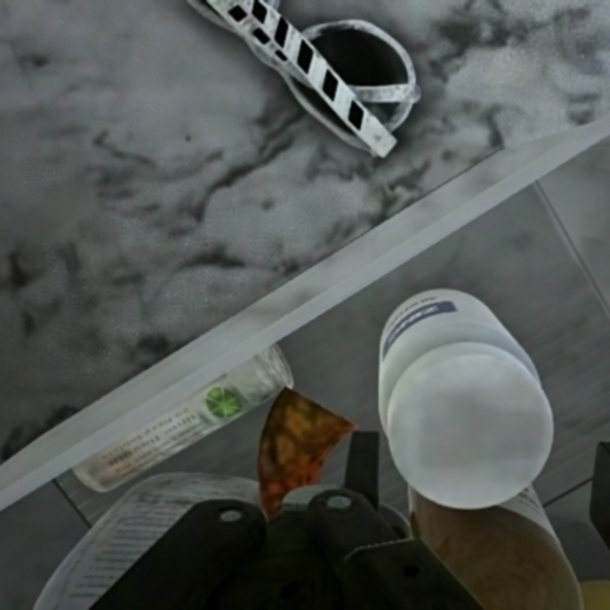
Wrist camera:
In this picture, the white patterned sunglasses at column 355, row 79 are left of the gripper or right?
left
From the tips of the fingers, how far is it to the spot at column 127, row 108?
about 7.8 inches
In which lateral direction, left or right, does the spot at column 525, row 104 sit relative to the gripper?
right
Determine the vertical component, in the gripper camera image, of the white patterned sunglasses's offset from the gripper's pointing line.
4.5 inches up
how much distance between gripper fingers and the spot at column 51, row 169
about 8.3 inches
